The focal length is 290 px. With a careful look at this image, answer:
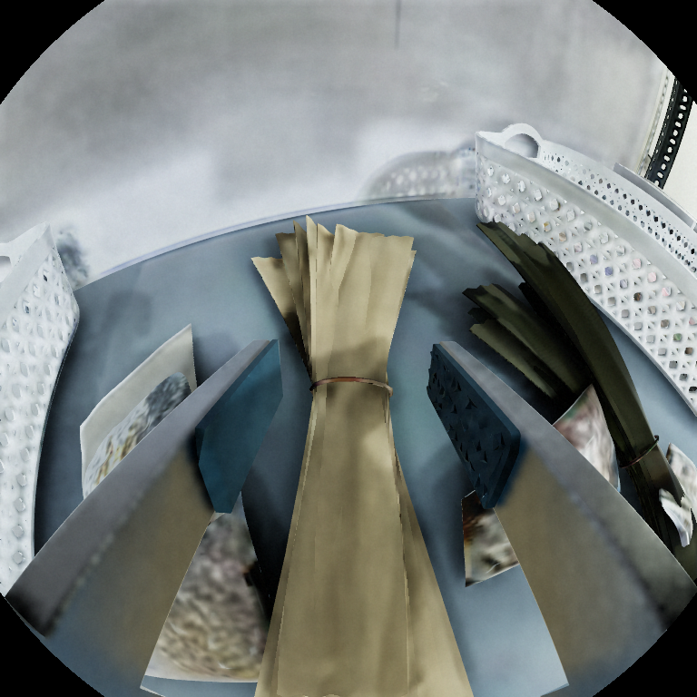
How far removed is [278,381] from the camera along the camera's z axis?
90 mm

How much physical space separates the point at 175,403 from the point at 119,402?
0.041 metres

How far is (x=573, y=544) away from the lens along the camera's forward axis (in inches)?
0.91

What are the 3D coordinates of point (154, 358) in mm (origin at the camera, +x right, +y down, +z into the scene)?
(-94, 5, 121)

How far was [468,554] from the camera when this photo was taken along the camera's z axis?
70 mm

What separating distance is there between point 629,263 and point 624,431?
0.099 metres

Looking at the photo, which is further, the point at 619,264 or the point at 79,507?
the point at 619,264

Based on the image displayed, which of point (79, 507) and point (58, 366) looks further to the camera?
point (58, 366)

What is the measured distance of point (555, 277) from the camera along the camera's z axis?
4.64 inches

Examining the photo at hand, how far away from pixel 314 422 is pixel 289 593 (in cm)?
5.4

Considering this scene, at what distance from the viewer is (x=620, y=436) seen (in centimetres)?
8.3

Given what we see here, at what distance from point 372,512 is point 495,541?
4.0cm

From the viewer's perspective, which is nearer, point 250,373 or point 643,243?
point 250,373

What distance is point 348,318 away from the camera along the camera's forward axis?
0.385 feet

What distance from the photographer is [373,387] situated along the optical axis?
0.099 metres

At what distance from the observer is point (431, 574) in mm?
69

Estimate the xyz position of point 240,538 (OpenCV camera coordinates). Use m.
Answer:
(-0.033, 0.058, 0.072)
